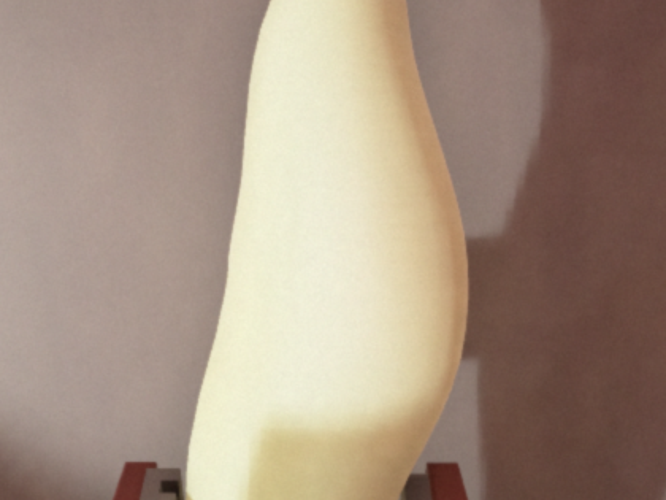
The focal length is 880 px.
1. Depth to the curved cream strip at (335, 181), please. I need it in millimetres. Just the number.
86
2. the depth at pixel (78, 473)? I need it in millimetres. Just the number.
148
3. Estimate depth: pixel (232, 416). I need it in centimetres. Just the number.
9.2
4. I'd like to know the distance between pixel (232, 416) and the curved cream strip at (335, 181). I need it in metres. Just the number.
0.027
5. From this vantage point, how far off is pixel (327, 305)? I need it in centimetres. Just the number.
8.6
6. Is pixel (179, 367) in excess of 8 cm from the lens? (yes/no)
yes
